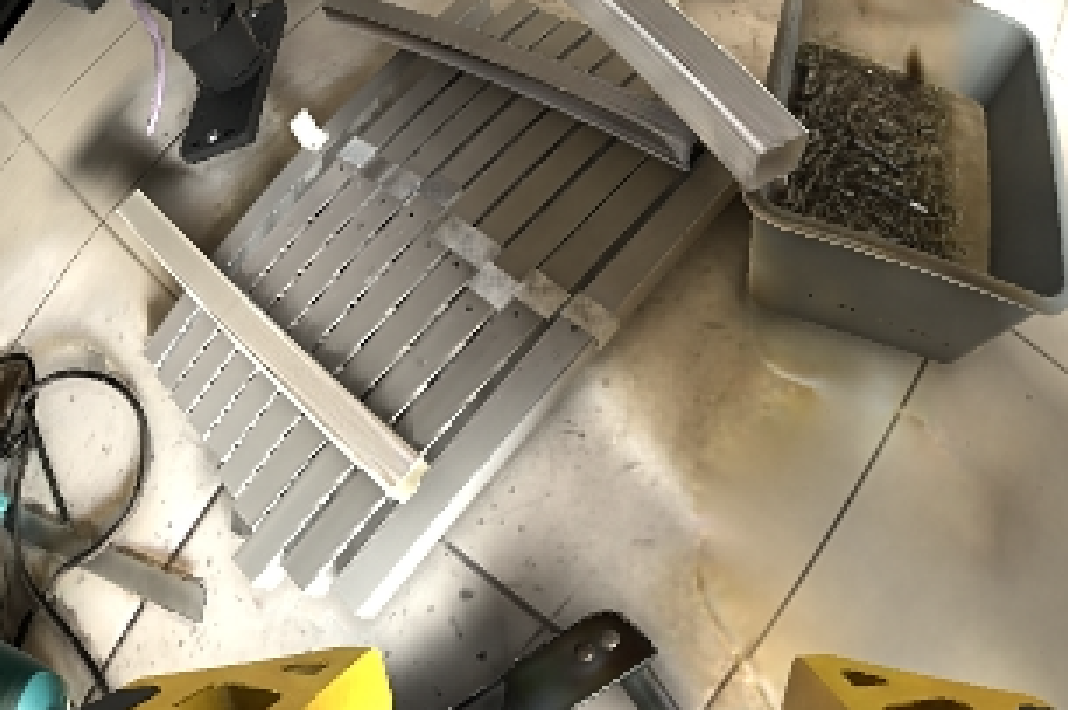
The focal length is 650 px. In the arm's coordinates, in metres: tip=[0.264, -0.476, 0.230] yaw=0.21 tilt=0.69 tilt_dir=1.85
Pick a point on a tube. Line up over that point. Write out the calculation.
Tube: at (719, 103)
Going straight down, the gripper lands at: (619, 640)
Gap right in the picture ≈ 0.040 m
Gap up in the picture ≈ 0.179 m
Picture right, in the arm's axes = (cos(yaw), sin(yaw)) = (cos(0.21), sin(0.21)) = (0.978, 0.208)
Picture up, in the arm's axes = (-sin(yaw), cos(yaw)) = (-0.208, 0.978)
Move = gap right · picture right + gap up · picture up = 0.040 · (0.978, 0.208) + 0.179 · (-0.208, 0.978) = (0.002, 0.183) m
Goal = tip + move = (0.264, -0.476) + (0.002, 0.183) = (0.266, -0.293) m
Length of the move = √(0.002² + 0.183²) = 0.183 m
Lined up to begin with (within 0.02 m)? 0.183 ≥ 0.02, so no
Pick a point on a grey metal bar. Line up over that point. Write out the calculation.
Grey metal bar: at (548, 372)
Going straight down, the gripper lands at: (619, 640)
Gap right in the picture ≈ -0.038 m
Gap up in the picture ≈ 0.135 m
Picture right, in the arm's axes = (cos(yaw), sin(yaw)) = (cos(0.21), sin(0.21)) = (0.978, 0.208)
Picture up, in the arm's axes = (-sin(yaw), cos(yaw)) = (-0.208, 0.978)
Move = gap right · picture right + gap up · picture up = -0.038 · (0.978, 0.208) + 0.135 · (-0.208, 0.978) = (-0.065, 0.124) m
Goal = tip + move = (0.264, -0.476) + (-0.065, 0.124) = (0.199, -0.352) m
Length of the move = √((-0.065)² + 0.124²) = 0.140 m
Lined up to begin with (within 0.02 m)? 0.140 ≥ 0.02, so no
